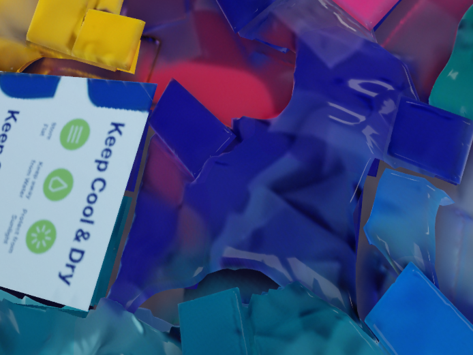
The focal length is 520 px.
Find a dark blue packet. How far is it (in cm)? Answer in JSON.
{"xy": [415, 142], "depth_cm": 27.2}
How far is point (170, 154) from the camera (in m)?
0.311
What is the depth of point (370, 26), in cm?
29.8
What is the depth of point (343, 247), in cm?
26.9
